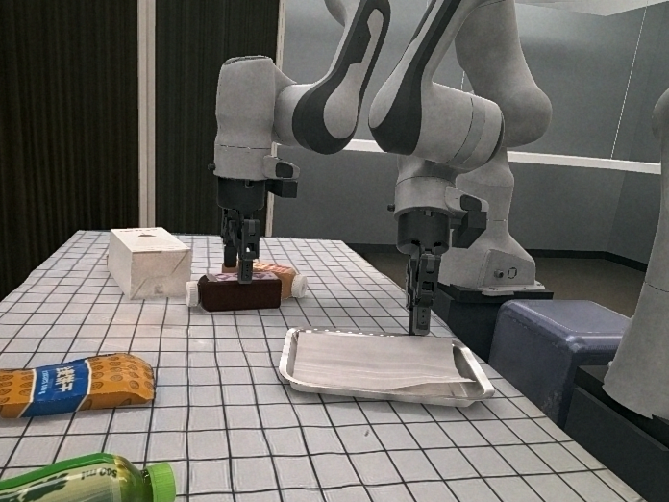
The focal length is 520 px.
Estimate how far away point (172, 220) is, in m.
1.707
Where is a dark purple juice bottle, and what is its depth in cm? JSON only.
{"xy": [214, 287], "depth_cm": 83.5}
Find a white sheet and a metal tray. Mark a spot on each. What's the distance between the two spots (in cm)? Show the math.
White sheet: at (432, 363), depth ≈ 69.9 cm
Metal tray: at (449, 390), depth ≈ 64.1 cm
Difference across the image ≈ 2.4 cm
Depth difference = 69.9 - 64.1 = 5.8 cm
Total distance = √(difference across the image² + depth difference²) = √(2.4² + 5.8²) = 6.3 cm
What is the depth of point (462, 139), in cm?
66.9
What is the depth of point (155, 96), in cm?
156.0
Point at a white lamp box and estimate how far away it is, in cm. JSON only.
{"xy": [137, 277], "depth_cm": 86.8}
